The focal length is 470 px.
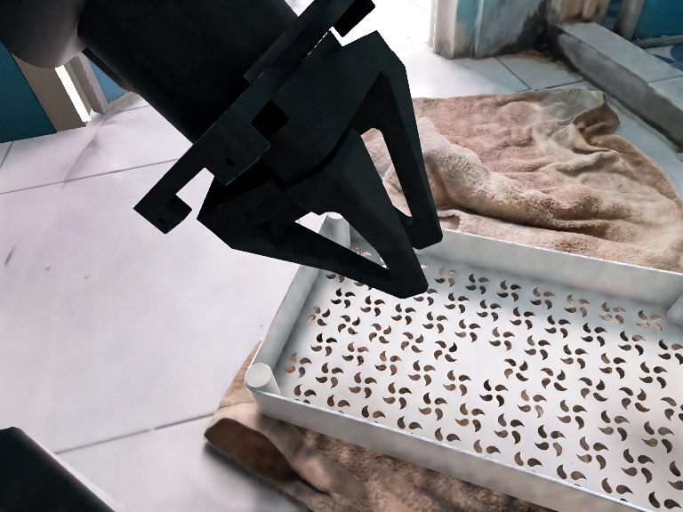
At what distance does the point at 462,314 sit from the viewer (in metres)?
0.40

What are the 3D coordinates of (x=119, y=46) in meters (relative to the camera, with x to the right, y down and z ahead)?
(-0.064, -0.061, 0.136)

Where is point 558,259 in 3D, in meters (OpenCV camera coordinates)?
(0.180, 0.003, 0.390)

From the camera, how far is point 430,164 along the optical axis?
1.632 feet

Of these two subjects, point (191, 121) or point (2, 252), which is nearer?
point (191, 121)

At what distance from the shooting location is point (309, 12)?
0.12 meters

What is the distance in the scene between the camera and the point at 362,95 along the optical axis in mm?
151

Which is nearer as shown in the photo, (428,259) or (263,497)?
(263,497)

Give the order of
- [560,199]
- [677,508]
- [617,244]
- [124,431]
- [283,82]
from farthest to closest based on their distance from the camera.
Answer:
[560,199] → [617,244] → [124,431] → [677,508] → [283,82]

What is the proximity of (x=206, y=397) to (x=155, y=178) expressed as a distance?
0.35 meters

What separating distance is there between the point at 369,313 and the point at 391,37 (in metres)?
0.68

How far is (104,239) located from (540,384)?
1.602 ft

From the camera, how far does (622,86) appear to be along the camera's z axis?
0.66m

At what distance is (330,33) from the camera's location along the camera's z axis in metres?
0.15

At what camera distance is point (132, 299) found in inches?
19.13

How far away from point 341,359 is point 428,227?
20.8cm

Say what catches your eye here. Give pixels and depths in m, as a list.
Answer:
- white perforated shelf (558, 266): 0.396 m

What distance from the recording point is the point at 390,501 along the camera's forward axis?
318 millimetres
